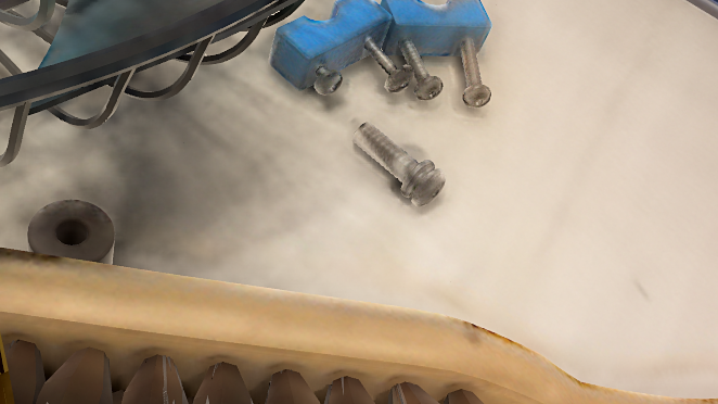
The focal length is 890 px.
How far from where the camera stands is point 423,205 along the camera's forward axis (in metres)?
0.19

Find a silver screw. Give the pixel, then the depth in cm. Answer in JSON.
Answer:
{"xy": [373, 143], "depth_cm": 19.0}

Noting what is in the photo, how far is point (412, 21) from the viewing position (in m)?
0.21

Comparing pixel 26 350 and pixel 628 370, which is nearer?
pixel 26 350

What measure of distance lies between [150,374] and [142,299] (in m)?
0.01

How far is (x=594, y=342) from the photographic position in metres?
0.18

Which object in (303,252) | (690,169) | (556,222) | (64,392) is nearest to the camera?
(64,392)

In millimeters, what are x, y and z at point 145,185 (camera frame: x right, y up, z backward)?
(-41, 3, -175)

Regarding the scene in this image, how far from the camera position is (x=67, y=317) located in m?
0.11

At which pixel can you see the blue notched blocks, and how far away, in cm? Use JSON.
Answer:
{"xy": [447, 37], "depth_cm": 21.5}

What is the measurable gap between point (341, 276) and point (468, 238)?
0.03 meters

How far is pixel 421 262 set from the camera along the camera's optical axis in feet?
0.59

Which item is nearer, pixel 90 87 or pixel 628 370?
pixel 90 87

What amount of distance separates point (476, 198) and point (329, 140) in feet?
0.11

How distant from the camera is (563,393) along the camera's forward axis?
13.5cm

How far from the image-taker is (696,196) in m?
0.22

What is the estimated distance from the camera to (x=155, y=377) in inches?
4.27

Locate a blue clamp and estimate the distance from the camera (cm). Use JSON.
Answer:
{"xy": [313, 50], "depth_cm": 19.4}

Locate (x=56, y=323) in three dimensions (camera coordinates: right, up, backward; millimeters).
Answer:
(-36, -15, -108)

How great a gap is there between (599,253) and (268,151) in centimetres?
7.6
